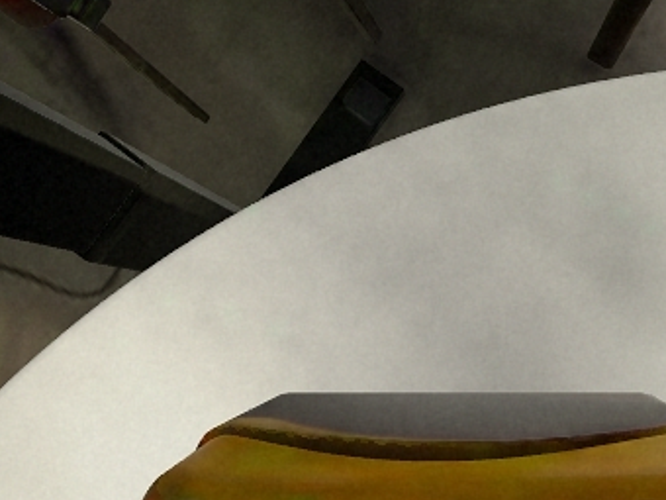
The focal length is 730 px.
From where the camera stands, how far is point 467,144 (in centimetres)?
27.5

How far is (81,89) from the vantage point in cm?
107.7

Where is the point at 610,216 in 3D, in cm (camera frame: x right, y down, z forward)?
(10.4, -1.3, 26.2)

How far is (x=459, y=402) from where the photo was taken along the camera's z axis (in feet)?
0.389

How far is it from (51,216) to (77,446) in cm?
24.5

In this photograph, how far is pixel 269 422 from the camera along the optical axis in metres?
0.105

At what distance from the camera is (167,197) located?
0.605 metres

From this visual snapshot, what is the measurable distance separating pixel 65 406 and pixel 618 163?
0.745 feet

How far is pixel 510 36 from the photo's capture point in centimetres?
99.0

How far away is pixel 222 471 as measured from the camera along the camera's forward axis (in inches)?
3.44

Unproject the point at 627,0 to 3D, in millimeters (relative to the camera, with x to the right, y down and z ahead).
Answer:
(345, -291, 837)

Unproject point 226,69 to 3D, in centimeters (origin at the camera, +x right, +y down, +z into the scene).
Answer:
(-13.6, -24.0, 104.8)

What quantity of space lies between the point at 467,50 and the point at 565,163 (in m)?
0.773

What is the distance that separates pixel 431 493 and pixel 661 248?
21.4cm

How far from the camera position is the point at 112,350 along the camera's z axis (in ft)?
0.948

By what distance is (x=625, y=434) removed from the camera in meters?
0.090

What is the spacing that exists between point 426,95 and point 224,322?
30.44 inches

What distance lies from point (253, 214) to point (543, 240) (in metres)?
0.110
